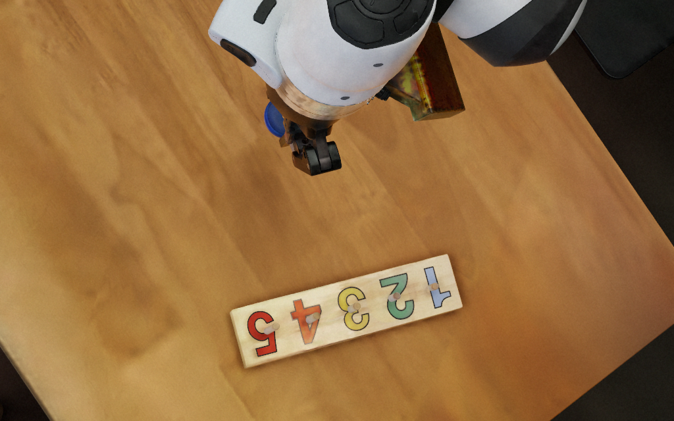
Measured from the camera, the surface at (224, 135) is 118.6 centimeters away.
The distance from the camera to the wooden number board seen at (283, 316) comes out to 115.7 centimeters.
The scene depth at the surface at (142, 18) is 118.6 centimeters.
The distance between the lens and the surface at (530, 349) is 122.0 centimeters.
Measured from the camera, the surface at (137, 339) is 113.5 centimeters away.
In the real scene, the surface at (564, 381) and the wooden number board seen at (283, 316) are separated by 28.7 centimeters, point to point.
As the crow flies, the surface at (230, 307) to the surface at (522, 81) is 37.6 centimeters.
